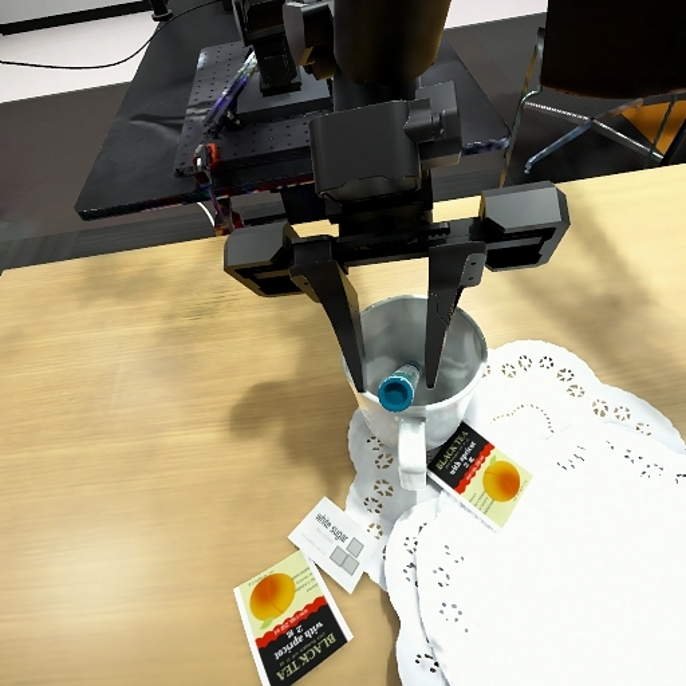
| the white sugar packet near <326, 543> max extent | 5.3 cm. |
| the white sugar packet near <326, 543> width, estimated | 3.8 cm. |
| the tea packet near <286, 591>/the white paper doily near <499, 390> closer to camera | The tea packet. |
